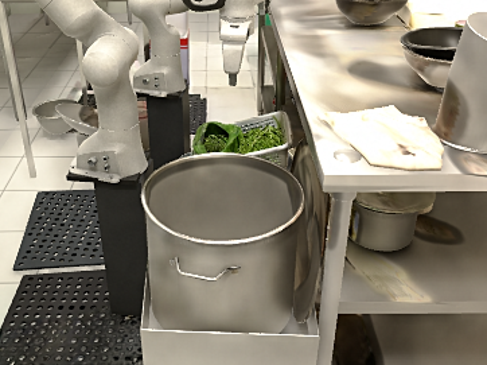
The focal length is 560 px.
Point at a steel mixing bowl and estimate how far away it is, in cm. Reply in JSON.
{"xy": [357, 11], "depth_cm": 165.0}
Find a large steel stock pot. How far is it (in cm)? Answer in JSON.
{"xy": [232, 225], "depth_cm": 146.5}
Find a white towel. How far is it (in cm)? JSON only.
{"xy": [408, 135], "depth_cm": 101.7}
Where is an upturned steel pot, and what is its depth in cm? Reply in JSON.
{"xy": [486, 54], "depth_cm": 92.3}
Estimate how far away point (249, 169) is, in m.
1.382
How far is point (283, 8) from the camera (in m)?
1.904
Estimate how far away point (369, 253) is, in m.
1.292
